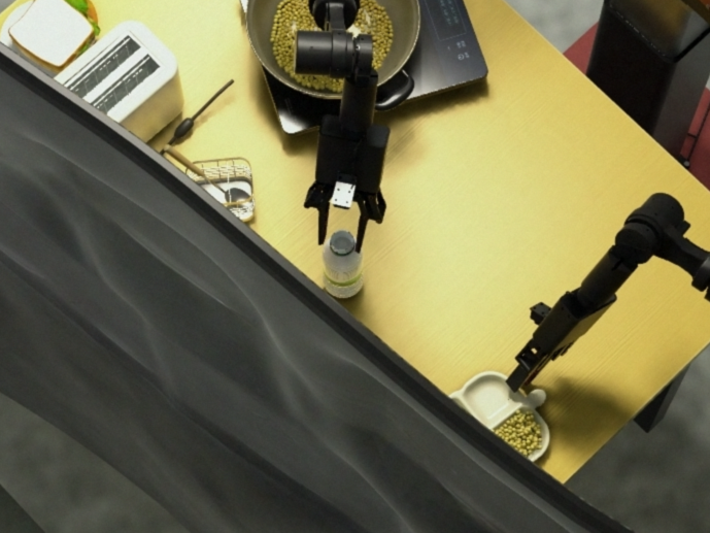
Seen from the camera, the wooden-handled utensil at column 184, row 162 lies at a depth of 3.49 m.
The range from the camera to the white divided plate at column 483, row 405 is 3.49 m.
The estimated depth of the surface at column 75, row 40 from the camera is 3.63 m.
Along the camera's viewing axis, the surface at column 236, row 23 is 3.69 m out.
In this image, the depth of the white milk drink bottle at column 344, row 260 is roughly 3.40 m.
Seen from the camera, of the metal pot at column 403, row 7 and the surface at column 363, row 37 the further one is the metal pot at column 403, row 7.
